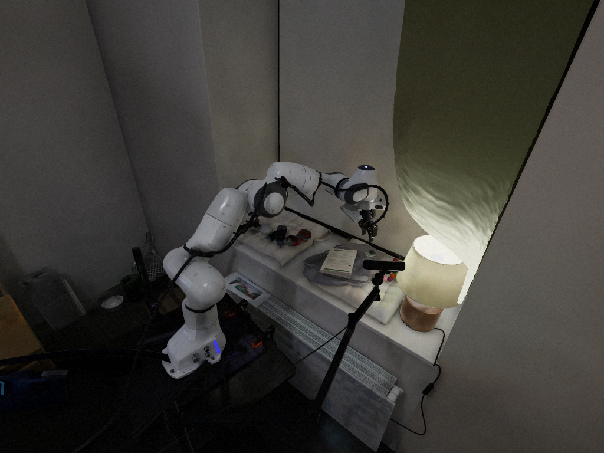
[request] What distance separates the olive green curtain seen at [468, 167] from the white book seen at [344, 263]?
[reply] 2.2 feet
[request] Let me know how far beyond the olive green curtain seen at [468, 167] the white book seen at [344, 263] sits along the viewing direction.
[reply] 1.5 feet
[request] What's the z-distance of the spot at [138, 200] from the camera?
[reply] 7.6 feet
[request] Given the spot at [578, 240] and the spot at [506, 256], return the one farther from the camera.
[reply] the spot at [506, 256]
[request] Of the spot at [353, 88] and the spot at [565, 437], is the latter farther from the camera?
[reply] no
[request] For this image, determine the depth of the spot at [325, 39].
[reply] 4.5 feet
